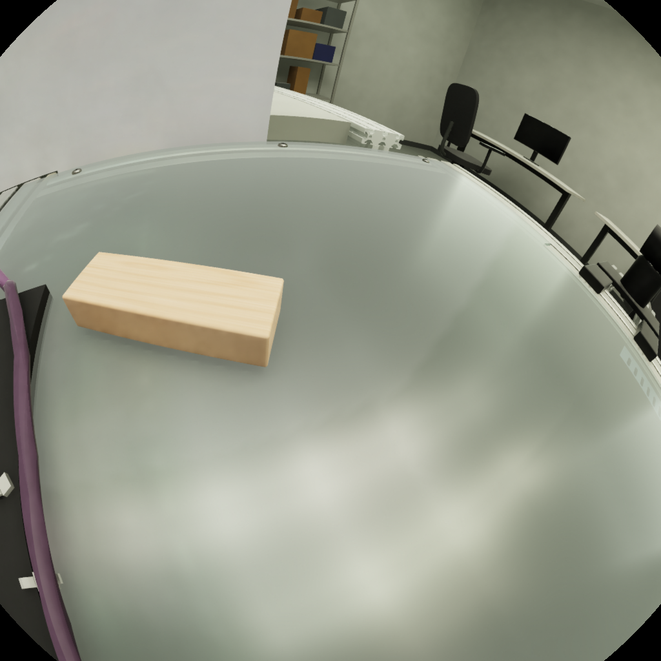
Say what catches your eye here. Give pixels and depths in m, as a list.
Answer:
- light wooden block (150, 288): 0.077 m

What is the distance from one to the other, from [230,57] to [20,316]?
0.26 meters

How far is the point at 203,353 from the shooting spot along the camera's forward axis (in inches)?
3.25

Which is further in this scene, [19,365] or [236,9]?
[236,9]

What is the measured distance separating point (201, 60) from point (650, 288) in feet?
1.81

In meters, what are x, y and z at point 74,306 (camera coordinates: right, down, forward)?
(-0.082, -0.008, 0.070)

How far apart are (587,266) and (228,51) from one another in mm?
400

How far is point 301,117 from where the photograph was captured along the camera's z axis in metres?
0.41

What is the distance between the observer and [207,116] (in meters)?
0.21

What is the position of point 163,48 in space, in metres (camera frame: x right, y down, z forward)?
(-0.140, -0.237, 0.138)

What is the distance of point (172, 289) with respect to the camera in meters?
0.08

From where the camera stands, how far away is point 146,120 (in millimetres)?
183

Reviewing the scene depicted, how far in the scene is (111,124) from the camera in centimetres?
16.7

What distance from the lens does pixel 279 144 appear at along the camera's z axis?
0.23m

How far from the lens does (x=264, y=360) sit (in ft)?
0.27

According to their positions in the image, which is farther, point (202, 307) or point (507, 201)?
point (507, 201)

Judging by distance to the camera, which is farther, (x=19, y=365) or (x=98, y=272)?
(x=98, y=272)
